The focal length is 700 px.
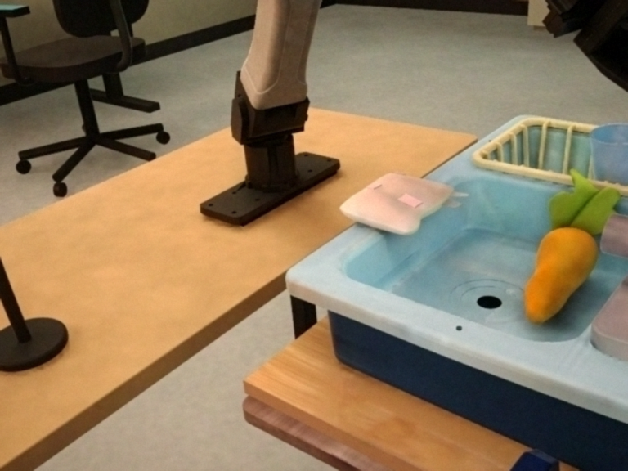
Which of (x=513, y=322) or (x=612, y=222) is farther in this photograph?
(x=513, y=322)

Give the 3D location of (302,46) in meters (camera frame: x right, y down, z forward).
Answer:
(-0.011, -0.192, 0.705)

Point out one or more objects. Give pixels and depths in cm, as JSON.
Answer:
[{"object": "orange carrot", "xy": [567, 249], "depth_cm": 52.4}, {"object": "yellow dish rack", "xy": [507, 133], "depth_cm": 68.2}]

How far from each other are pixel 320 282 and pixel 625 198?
26.4 centimetres

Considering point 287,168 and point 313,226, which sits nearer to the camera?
point 313,226

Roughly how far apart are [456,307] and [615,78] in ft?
0.82

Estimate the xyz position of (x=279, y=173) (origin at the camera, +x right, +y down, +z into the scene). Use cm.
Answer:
(-4.2, -7.5, 84.8)

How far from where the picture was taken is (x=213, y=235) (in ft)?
2.62

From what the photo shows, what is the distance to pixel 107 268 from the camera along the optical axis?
74.9 centimetres

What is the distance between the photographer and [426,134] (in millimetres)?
1037

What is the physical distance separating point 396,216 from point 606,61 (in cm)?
22.6

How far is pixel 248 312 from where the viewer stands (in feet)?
2.25

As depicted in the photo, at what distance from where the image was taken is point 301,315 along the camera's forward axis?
53.48 inches

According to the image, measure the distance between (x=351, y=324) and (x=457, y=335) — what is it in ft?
0.33

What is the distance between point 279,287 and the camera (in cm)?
71.5

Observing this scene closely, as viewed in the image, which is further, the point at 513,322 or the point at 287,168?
the point at 287,168

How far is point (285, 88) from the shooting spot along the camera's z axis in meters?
0.75

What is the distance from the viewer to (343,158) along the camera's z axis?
979 millimetres
